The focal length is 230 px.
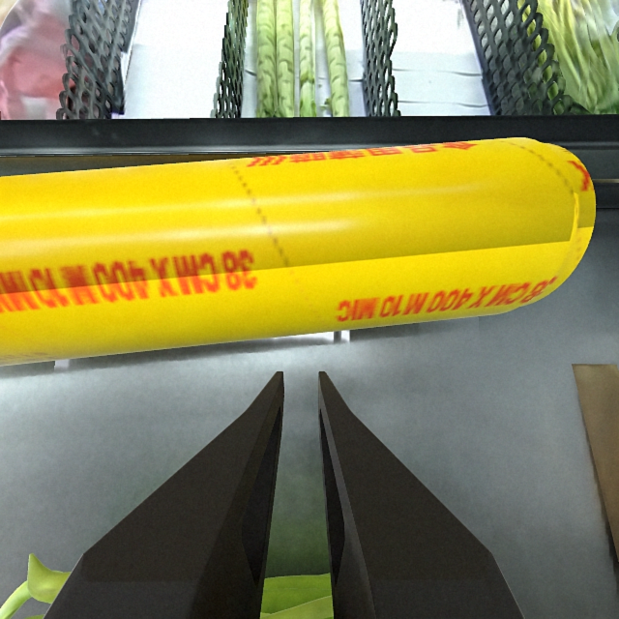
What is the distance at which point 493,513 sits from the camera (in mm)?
148

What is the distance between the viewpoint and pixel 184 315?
0.304ft

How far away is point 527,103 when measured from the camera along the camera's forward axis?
17.57 inches

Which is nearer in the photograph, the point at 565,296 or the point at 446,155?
the point at 446,155

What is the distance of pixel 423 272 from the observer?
0.091 meters

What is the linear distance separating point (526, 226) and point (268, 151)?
0.129 metres

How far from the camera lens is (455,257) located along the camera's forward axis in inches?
3.51

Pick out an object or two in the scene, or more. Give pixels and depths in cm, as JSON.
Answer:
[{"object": "celtuce stalk", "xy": [285, 20], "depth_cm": 52.6}, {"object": "black mesh divider", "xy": [545, 87], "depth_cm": 41.3}]

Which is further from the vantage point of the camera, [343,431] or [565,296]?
[565,296]

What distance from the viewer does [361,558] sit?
0.035m

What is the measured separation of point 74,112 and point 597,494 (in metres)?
0.795

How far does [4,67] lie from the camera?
36.6cm

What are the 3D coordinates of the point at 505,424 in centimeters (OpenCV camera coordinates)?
(13.4, 7.9, 15.8)

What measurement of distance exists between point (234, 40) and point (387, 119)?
0.573 m

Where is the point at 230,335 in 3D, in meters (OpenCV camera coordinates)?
(-0.037, 0.012, 0.107)

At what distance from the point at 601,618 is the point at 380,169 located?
28.6cm

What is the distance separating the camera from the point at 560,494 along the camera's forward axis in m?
0.150

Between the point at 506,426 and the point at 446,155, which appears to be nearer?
the point at 446,155
